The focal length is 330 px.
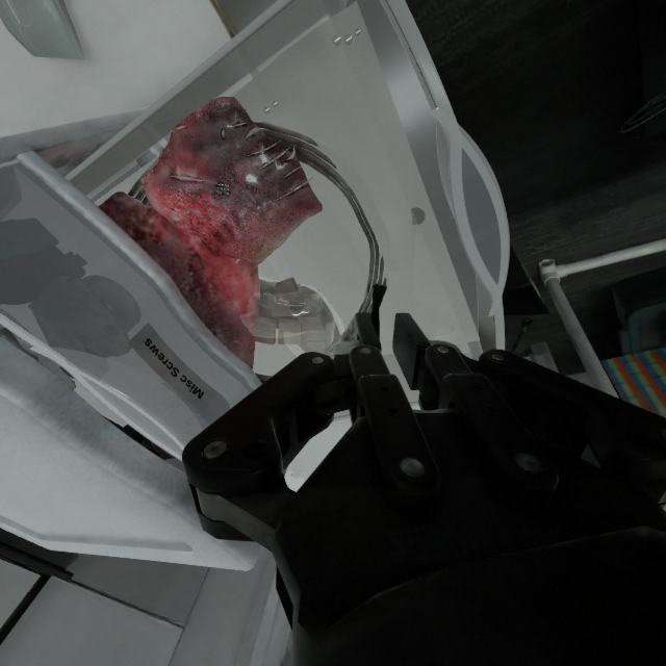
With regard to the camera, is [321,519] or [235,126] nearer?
[321,519]

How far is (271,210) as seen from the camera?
0.427 feet

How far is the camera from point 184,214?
0.135 m

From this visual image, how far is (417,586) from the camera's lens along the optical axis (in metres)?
0.039

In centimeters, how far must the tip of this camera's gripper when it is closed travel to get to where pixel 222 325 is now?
8.3

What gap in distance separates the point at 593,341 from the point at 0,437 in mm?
1448

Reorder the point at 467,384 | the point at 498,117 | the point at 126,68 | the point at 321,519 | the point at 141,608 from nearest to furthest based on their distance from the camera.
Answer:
the point at 321,519
the point at 467,384
the point at 126,68
the point at 498,117
the point at 141,608

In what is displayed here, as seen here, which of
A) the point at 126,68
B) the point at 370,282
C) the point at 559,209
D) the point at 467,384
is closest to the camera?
the point at 467,384

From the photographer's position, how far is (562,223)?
95.9 centimetres

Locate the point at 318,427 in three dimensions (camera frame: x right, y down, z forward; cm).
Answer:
(-0.5, 3.4, 11.9)

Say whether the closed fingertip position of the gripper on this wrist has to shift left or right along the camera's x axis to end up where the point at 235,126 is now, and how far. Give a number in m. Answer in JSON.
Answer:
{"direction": "left", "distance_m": 0.057}

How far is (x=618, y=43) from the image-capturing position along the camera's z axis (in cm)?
71.2

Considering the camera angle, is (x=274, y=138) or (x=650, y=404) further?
(x=650, y=404)

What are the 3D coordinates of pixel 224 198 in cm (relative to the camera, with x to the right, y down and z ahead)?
(-4.2, -5.1, 12.6)

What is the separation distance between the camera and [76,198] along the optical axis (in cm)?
11.3

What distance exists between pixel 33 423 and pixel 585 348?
0.998 m

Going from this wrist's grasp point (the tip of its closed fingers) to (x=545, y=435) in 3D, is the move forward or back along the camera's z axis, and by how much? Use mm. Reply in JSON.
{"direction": "back", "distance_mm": 60}

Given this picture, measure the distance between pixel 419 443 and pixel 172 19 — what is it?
0.753 ft

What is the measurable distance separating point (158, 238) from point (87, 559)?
1.218m

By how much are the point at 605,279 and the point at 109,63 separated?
51.07 inches

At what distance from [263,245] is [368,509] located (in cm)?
11.5

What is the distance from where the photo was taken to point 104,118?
0.453ft

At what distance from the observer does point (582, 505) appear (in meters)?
0.069

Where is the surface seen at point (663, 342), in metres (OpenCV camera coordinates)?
(0.923, 0.028, 0.923)

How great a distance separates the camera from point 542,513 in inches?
2.65

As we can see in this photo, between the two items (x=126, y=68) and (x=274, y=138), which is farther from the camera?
(x=126, y=68)

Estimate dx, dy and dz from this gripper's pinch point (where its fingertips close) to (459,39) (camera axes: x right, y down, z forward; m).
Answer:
(0.266, -0.673, 0.589)
